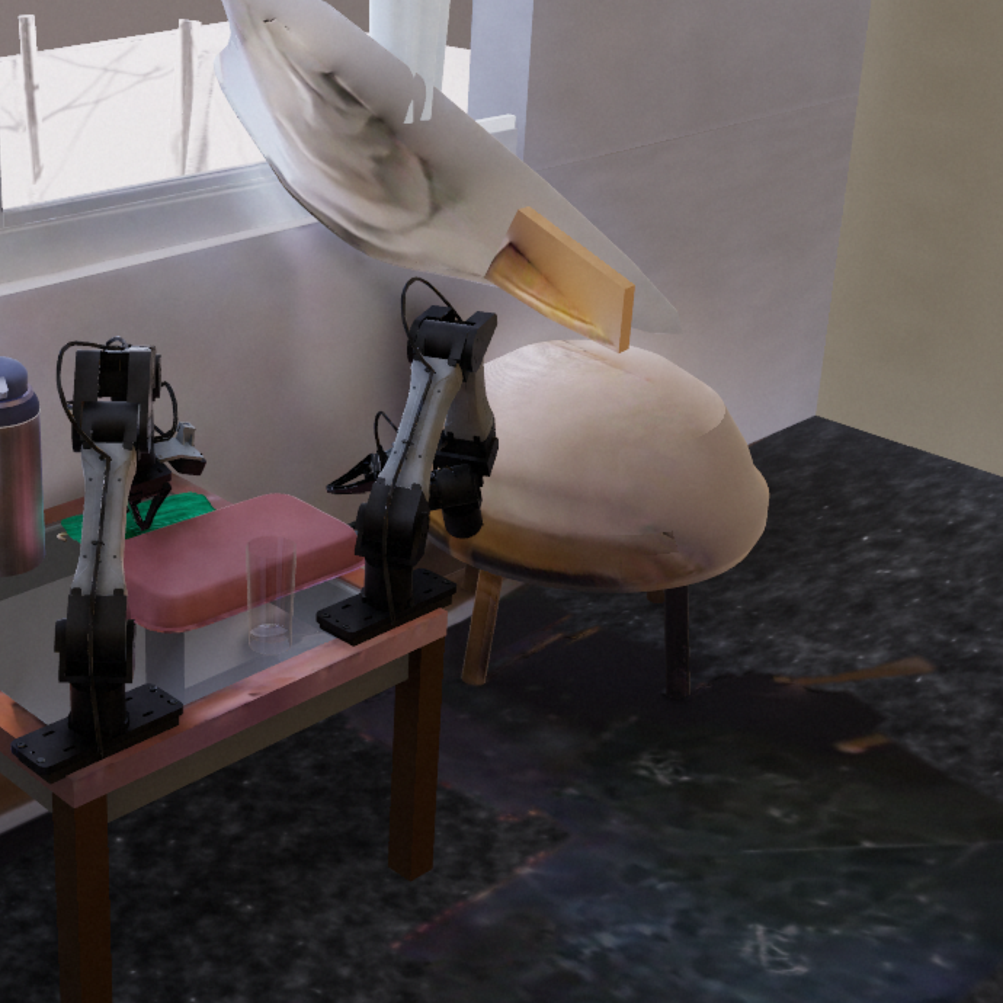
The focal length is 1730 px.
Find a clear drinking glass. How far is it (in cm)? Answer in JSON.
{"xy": [265, 583], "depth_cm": 211.0}
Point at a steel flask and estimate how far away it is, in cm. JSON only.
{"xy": [13, 467], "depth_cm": 228.3}
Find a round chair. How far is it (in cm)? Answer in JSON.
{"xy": [643, 455], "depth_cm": 265.1}
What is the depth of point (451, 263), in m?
2.816
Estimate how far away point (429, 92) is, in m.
2.627
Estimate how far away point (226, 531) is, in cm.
238.8
